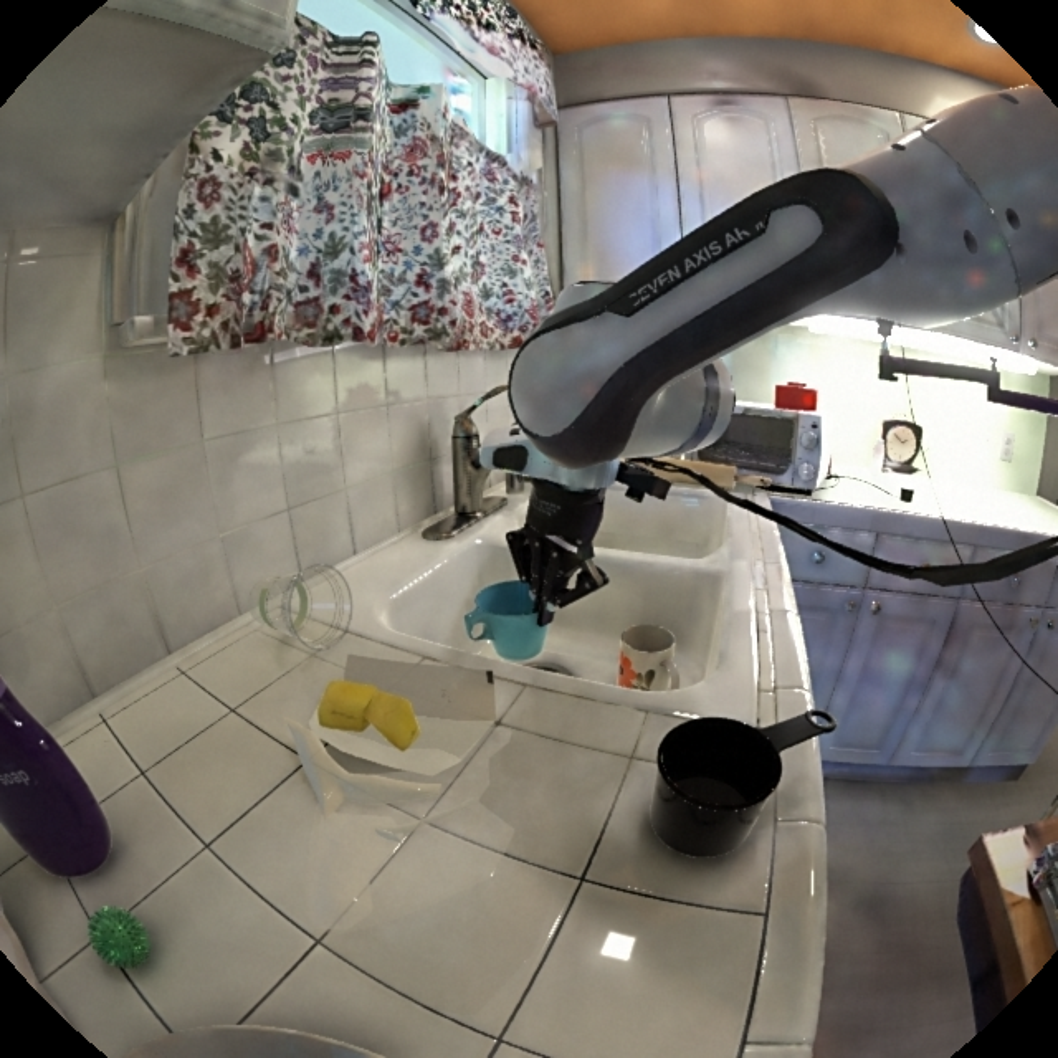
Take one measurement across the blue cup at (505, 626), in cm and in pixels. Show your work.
True span ≈ 10.3 cm
Edges: (486, 587), (523, 661)
Apparent span = √((523 - 486)² + (661 - 587)²) = 83 px
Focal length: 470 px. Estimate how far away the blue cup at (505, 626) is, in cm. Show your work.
Distance from the camera = focal length × true span / apparent span = 470 × 10.3 / 83 = 58.3 cm
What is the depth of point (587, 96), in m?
1.080
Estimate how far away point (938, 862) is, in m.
0.719
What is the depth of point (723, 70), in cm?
87.5
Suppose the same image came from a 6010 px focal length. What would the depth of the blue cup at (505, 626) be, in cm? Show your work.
Distance from the camera = focal length × true span / apparent span = 6010 × 10.3 / 83 = 745.8 cm
